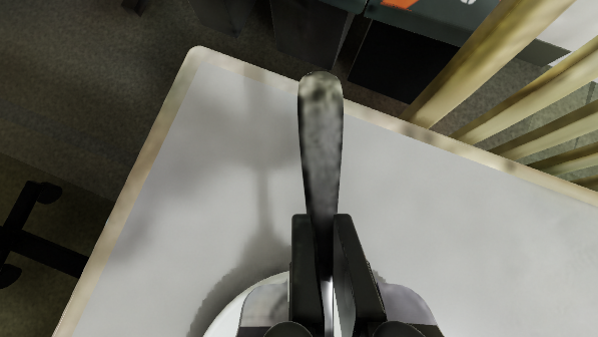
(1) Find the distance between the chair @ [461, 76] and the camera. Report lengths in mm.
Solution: approx. 188 mm
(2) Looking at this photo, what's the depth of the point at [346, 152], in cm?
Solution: approx. 14.4 cm
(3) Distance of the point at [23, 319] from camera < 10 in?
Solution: no
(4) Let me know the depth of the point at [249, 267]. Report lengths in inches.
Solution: approx. 5.3 in
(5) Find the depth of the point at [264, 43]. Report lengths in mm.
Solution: approx. 957 mm
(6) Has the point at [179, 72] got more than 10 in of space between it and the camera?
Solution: no
